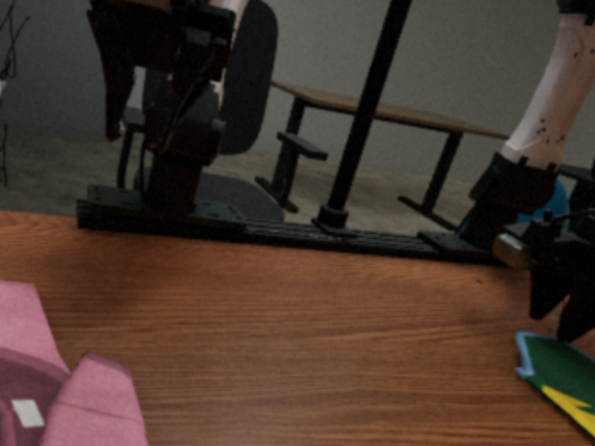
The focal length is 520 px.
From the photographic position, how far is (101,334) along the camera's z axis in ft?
1.31

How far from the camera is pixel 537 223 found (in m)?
0.55

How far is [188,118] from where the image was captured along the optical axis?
561 mm

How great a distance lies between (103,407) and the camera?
0.28 meters

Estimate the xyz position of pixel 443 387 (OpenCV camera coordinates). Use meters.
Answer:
(0.121, 0.145, 0.489)

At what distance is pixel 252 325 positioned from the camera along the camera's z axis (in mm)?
486

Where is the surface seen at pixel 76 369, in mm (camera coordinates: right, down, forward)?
(-141, 93, 306)

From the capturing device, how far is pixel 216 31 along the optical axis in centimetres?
36.4

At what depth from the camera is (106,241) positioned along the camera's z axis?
0.56 m

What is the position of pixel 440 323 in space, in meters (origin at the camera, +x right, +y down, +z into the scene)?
(0.148, 0.112, 0.614)

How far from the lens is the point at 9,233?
51.0 cm

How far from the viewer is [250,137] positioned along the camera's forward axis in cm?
195.4
